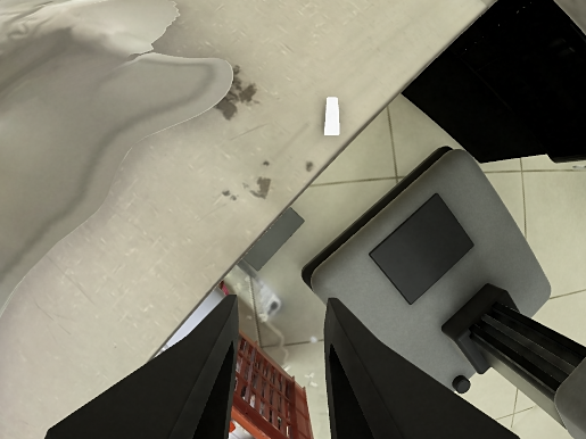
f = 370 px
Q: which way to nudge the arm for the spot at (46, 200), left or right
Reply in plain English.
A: Left, I think.
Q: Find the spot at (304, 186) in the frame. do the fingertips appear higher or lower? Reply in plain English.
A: In the frame, the fingertips appear lower than the spot at (304, 186).
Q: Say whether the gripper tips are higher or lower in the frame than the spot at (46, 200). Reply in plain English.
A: The gripper tips are lower in the frame.
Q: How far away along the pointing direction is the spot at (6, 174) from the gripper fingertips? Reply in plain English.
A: 5.0 centimeters in the pointing direction.
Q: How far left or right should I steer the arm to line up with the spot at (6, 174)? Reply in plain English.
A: Close to 13.1 centimeters left.
